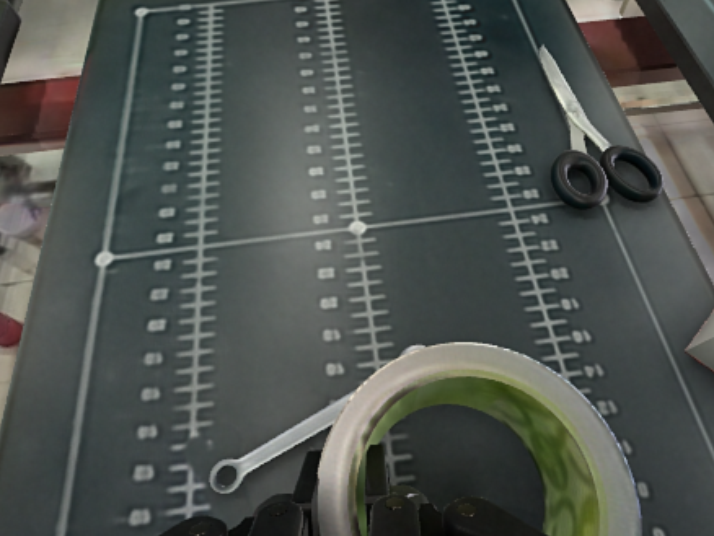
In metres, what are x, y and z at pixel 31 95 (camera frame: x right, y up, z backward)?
(-0.312, 0.163, -0.442)

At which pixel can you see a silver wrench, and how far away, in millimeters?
(269, 453), 202 millimeters

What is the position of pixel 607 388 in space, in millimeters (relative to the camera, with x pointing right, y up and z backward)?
(134, -65, -211)

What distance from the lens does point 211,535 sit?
9.7cm

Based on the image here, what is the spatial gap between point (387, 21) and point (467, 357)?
1.086ft

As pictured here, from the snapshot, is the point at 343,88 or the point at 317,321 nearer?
the point at 317,321

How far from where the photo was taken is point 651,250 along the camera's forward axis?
0.251 m

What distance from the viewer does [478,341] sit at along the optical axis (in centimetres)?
22.9

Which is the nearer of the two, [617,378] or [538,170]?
[617,378]

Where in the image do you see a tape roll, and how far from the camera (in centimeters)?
(603, 484), 12.0 centimeters

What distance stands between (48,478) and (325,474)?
17.0 centimetres

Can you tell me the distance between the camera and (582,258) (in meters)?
0.251

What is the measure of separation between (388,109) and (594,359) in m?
0.222

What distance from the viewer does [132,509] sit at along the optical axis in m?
0.198

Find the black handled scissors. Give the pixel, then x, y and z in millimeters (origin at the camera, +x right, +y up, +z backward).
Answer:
(559, 181), at (130, 53, -269)

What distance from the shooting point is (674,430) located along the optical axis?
0.198 metres

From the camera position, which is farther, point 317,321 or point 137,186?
point 137,186

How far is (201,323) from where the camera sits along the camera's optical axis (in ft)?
0.806

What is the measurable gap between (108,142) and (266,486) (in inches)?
10.55

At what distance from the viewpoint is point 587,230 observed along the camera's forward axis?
0.261 meters
